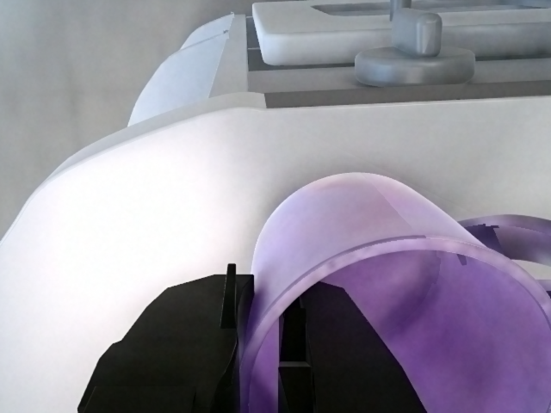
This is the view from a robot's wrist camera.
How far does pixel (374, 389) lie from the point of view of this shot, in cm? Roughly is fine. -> 7 centimeters.
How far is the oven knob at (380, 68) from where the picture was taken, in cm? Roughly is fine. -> 18 centimeters.
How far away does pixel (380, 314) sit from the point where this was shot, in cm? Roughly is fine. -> 14 centimeters.
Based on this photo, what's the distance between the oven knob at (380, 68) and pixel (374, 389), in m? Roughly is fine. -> 0.12 meters.
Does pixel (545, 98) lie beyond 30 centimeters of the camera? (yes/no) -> No.
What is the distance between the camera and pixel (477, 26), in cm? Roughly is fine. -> 23 centimeters.
